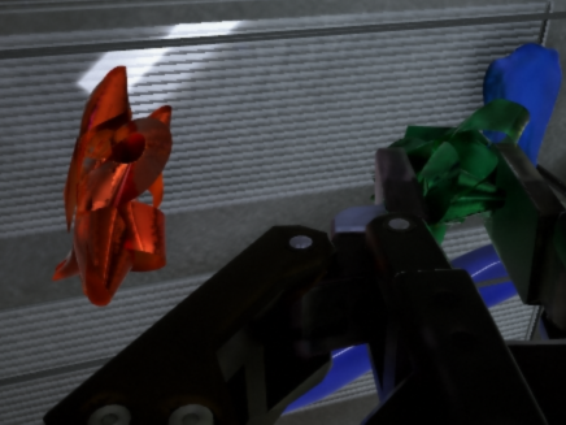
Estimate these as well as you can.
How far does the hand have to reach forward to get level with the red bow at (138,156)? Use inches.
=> 0.5 inches from the fingertips.
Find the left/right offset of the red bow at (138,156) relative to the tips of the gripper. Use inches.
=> About 3.1 inches left.
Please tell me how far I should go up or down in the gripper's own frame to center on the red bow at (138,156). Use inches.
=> Roughly 0.1 inches up.
